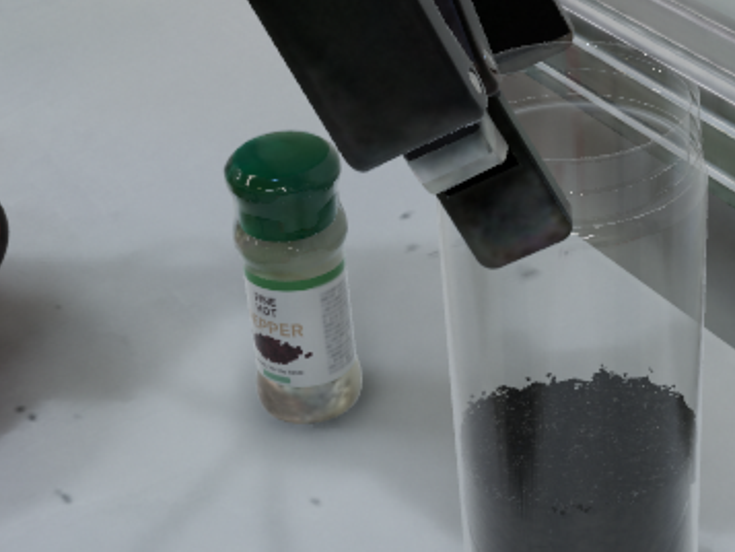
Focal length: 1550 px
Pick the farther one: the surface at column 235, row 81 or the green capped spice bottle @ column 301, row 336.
the surface at column 235, row 81
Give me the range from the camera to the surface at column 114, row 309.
~627 millimetres
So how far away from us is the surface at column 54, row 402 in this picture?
~579 millimetres
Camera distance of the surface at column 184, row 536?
~512 millimetres
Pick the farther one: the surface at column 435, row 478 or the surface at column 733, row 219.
the surface at column 733, row 219
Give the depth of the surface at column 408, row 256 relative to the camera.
~639 millimetres
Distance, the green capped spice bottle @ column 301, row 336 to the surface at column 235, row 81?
~286 millimetres
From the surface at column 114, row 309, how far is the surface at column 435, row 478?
~171 millimetres
